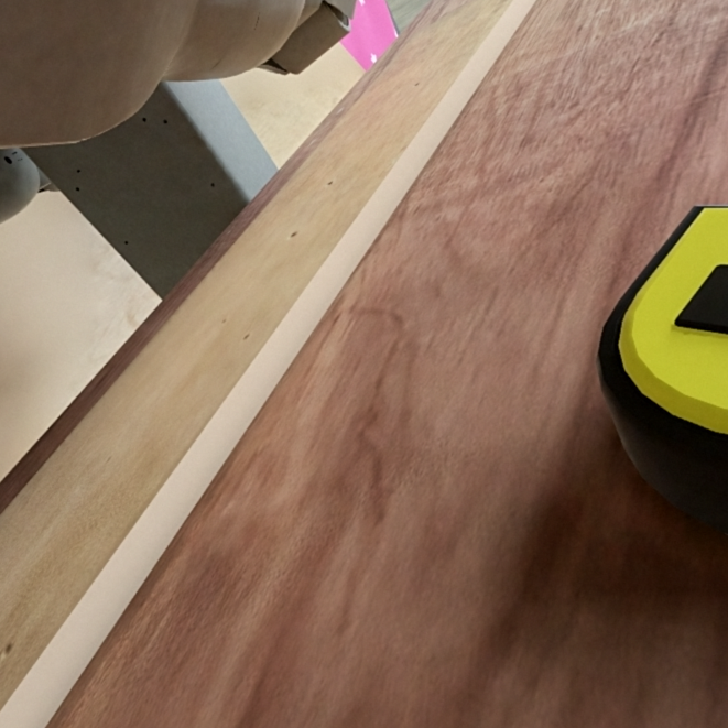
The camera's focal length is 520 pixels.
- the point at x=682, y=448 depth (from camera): 10 cm
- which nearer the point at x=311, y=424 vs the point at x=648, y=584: the point at x=648, y=584
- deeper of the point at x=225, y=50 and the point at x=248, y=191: the point at x=248, y=191
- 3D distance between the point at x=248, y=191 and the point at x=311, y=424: 44 cm
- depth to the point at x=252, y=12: 24 cm
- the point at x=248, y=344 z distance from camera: 25 cm
